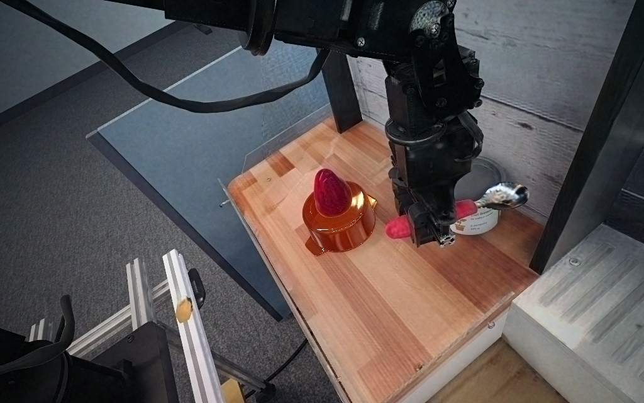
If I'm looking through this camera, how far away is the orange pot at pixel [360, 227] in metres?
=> 0.345
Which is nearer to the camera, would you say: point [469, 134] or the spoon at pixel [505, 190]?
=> point [469, 134]
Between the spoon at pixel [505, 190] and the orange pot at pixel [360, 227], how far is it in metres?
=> 0.143
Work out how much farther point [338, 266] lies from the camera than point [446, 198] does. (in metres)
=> 0.139
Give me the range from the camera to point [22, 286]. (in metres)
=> 1.393
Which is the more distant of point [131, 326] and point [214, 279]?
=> point [214, 279]
